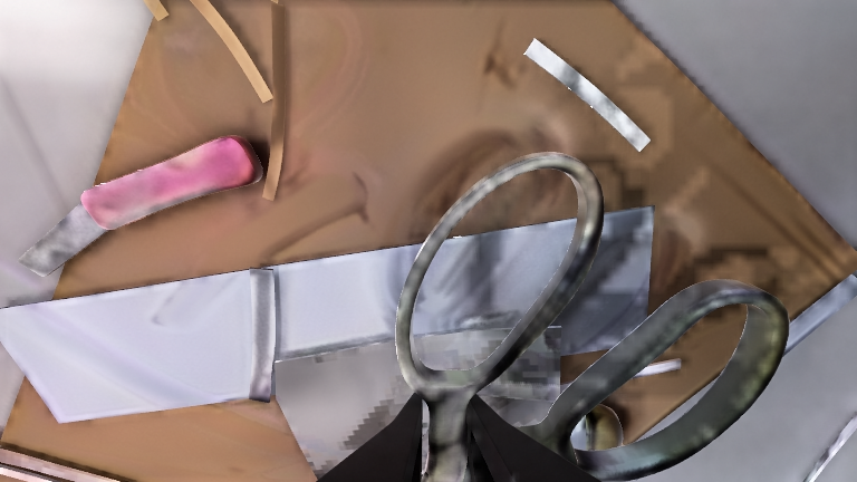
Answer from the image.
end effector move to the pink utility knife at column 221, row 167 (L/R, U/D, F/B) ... Left: 82 mm, up: 92 mm, forward: 11 mm
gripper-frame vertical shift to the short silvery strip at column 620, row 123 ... Up: 108 mm
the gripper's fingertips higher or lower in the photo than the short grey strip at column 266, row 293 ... Lower
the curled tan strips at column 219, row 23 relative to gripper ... Left: 76 mm, up: 138 mm, forward: 9 mm
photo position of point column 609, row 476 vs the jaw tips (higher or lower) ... Lower
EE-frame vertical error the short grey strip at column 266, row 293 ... Up: 37 mm
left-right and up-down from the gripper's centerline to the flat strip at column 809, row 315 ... Right: 178 mm, up: 21 mm
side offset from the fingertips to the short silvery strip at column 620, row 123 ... Right: 65 mm
